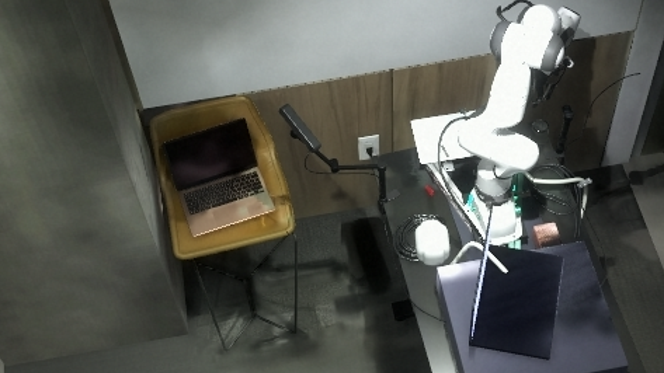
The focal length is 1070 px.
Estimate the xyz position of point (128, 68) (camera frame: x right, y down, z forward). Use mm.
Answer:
(-704, -410, 3715)

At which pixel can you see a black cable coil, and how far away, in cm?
[413,219], 358.6 cm

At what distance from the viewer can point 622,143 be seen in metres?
4.616

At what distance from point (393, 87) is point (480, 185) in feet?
2.593

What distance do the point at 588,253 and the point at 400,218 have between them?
0.627m

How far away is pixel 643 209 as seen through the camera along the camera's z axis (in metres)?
4.602

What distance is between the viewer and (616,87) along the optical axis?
168.12 inches

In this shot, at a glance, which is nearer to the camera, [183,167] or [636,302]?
[183,167]

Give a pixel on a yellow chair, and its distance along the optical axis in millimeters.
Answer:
[174,118], 3797 millimeters

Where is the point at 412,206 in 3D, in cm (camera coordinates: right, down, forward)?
(27.1, 6.9, 362.3)

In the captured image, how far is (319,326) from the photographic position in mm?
4379

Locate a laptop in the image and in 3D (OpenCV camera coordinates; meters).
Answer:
(221, 199), at (-0.397, 0.048, 3.842)

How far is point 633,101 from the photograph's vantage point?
437.4 cm

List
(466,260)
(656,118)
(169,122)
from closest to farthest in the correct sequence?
1. (466,260)
2. (169,122)
3. (656,118)

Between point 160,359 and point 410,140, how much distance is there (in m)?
1.343

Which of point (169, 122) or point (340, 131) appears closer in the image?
point (169, 122)

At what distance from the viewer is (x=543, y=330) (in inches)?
125.26

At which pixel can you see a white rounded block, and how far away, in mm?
(434, 248), 3395 mm

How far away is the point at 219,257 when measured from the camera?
4588mm

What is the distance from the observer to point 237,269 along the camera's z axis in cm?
454.8

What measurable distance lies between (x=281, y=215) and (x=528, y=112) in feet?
3.835
